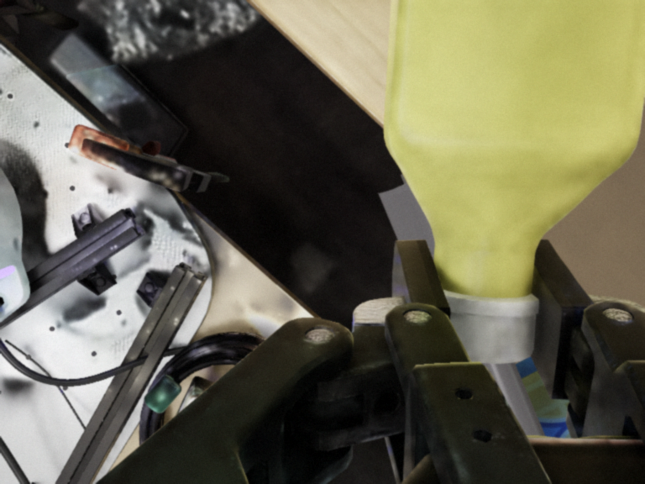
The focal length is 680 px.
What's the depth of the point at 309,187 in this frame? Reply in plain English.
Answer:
I'd estimate 135.9 cm.
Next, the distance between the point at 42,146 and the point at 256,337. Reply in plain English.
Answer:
Around 23.6 cm, point to point.
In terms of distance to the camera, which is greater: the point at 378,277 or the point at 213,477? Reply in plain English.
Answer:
The farther one is the point at 378,277.
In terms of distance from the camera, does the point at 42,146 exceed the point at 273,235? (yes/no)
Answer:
No.
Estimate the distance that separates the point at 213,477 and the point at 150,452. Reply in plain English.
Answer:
It's about 1.0 cm.
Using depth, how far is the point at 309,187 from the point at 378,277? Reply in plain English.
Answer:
They're about 22.9 cm apart.
